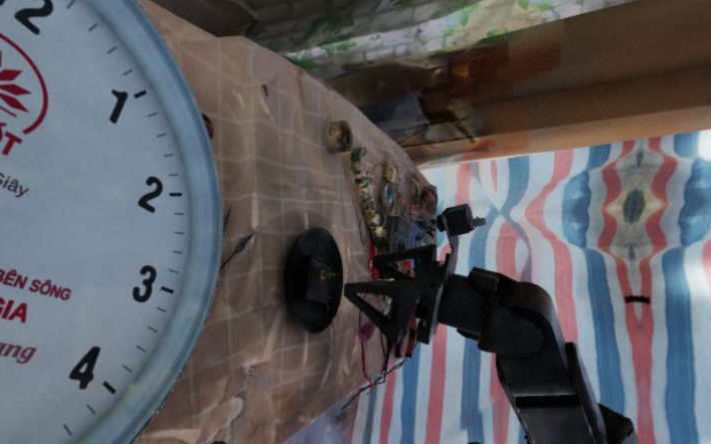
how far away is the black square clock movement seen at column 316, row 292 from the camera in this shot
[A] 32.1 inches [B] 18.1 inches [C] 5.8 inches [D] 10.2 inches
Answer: B
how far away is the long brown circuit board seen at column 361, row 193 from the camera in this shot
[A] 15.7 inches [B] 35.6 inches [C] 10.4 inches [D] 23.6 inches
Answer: D
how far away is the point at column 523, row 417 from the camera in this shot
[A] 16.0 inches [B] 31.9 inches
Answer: A
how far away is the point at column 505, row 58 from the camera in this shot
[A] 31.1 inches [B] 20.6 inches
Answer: A
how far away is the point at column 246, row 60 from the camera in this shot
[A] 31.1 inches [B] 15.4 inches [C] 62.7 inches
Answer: B
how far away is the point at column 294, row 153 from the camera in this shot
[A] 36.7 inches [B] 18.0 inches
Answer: B
